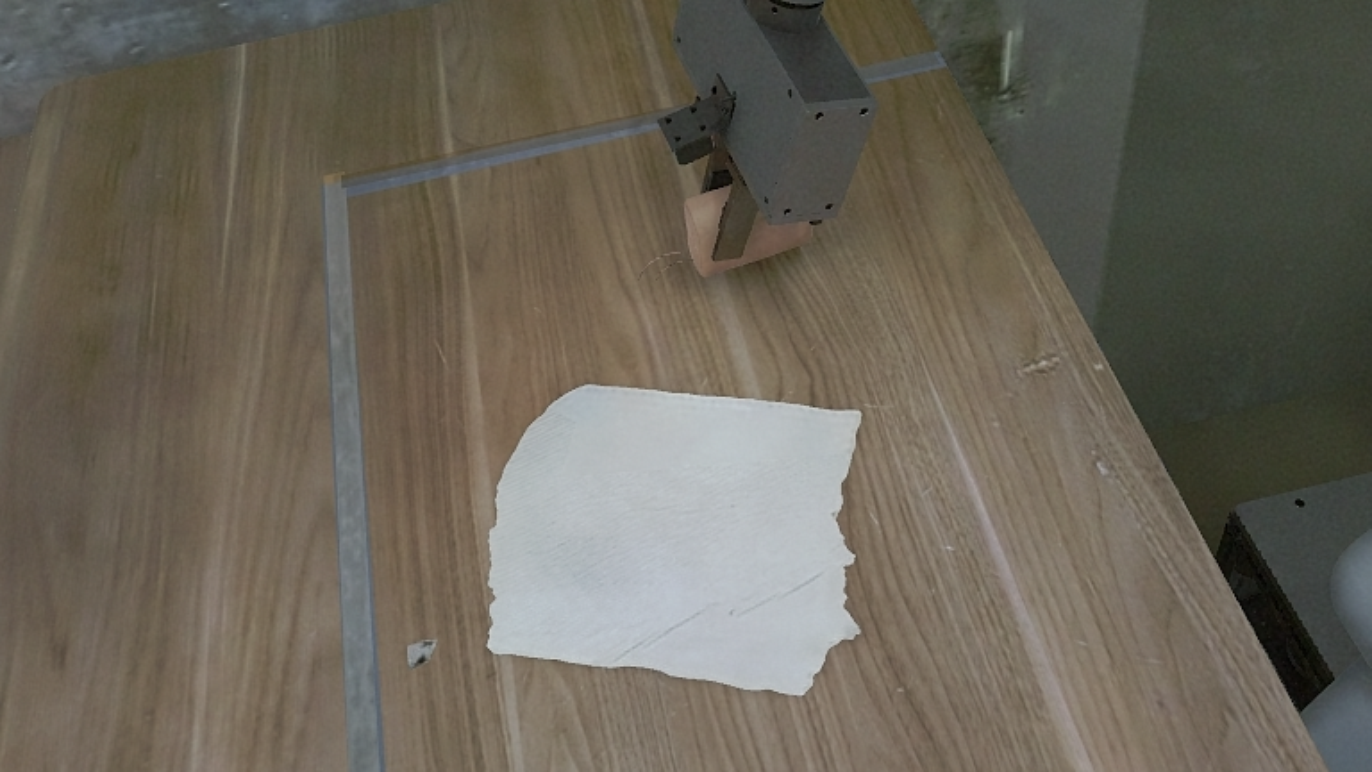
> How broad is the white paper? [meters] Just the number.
0.215
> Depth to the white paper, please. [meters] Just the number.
0.756
